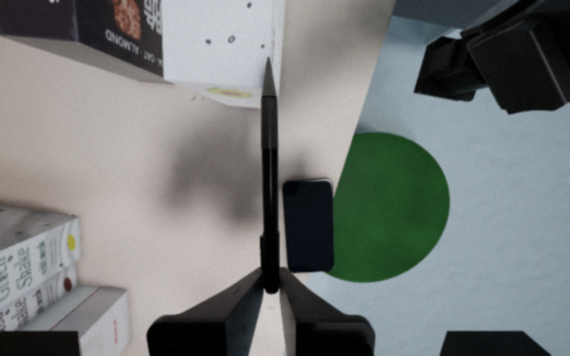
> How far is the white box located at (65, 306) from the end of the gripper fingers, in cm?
37.2
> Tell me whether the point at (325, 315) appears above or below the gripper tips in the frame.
below
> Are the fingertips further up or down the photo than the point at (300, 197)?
down
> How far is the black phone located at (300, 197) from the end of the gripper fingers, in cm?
17.4
